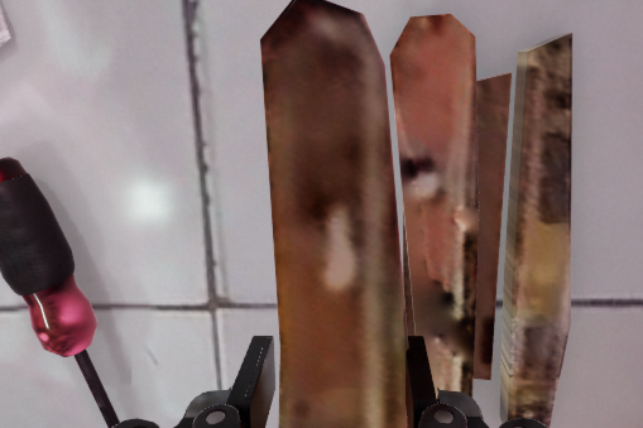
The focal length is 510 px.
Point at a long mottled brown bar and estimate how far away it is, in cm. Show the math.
Position in the image: (536, 221)
Edge pixels: (506, 229), (570, 231)
Apparent span = √((570 − 506)² + (231 − 229)²) = 64 px
Actual span ≈ 3.2 cm
Distance = focal length × actual span ÷ apparent span = 510 × 3.2 ÷ 64 = 25.5 cm
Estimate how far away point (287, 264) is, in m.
0.158
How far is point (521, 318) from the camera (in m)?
0.271
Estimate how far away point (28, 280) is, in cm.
25.6
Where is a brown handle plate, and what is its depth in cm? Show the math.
Position in the image: (340, 197)
Edge pixels: (273, 238), (399, 233)
Apparent span = √((399 − 273)² + (238 − 233)²) = 126 px
Actual span ≈ 3.9 cm
Distance = focal length × actual span ÷ apparent span = 510 × 3.9 ÷ 126 = 15.8 cm
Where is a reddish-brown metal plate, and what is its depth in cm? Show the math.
Position in the image: (437, 150)
Edge pixels: (403, 206), (478, 205)
Apparent span = √((478 − 403)² + (206 − 205)²) = 75 px
Actual span ≈ 3.8 cm
Distance = focal length × actual span ÷ apparent span = 510 × 3.8 ÷ 75 = 25.8 cm
